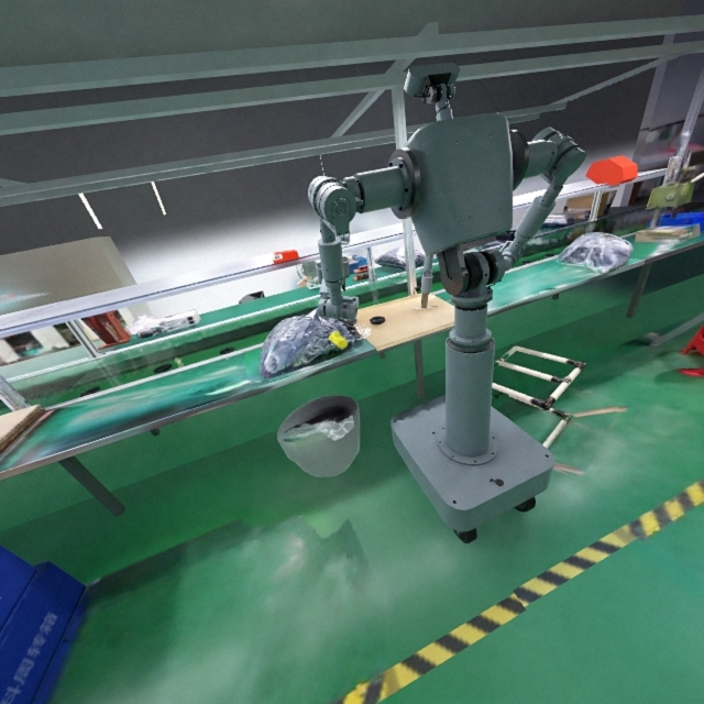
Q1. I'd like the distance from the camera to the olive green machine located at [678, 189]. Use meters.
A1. Depth: 1.69m.

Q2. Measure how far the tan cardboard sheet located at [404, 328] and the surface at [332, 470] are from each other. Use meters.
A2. 0.83m or so.

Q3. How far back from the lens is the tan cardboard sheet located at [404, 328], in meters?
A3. That's 1.33m.

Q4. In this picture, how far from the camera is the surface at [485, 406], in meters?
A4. Looks like 0.99m.

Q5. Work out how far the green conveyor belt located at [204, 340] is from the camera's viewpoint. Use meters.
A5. About 1.75m from the camera.

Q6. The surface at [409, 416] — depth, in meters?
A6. 1.38m from the camera.

